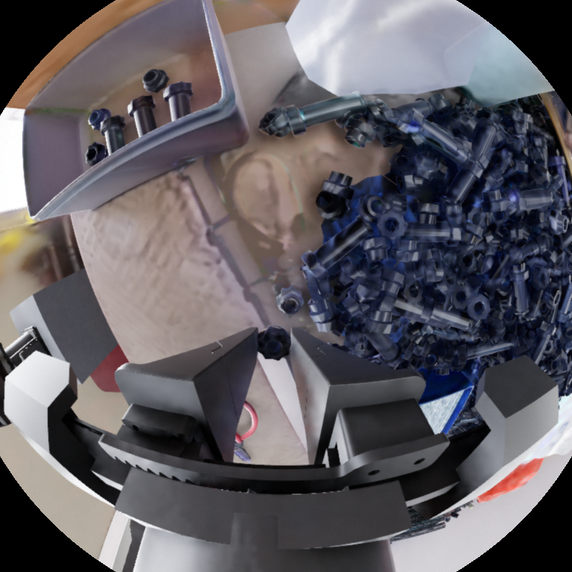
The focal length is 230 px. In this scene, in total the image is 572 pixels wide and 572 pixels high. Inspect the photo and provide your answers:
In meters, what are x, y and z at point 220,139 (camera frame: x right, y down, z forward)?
(-0.035, -0.078, 0.101)

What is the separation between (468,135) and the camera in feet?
0.307

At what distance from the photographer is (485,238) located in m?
0.116

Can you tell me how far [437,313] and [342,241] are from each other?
8.2 centimetres

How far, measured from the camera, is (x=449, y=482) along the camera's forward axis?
3.5 cm

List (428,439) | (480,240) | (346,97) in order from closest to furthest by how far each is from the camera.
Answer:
(428,439) → (346,97) → (480,240)

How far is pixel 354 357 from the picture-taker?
0.223 feet

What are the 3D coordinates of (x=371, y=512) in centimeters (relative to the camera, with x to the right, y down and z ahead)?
(1.3, 3.5, 2.1)

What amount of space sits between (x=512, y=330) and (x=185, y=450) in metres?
0.241

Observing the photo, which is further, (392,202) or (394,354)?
(394,354)

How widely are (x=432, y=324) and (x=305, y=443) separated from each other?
0.189m

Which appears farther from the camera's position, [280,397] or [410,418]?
[280,397]

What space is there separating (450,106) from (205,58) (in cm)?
17.0

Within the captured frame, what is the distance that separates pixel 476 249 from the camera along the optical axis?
127 millimetres

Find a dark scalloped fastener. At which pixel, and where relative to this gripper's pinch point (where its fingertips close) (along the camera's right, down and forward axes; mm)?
(278, 344), offset (0, 6, -2)

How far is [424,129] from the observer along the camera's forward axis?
0.093m

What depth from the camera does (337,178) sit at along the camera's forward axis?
0.113 meters

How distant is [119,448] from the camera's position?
0.120 feet
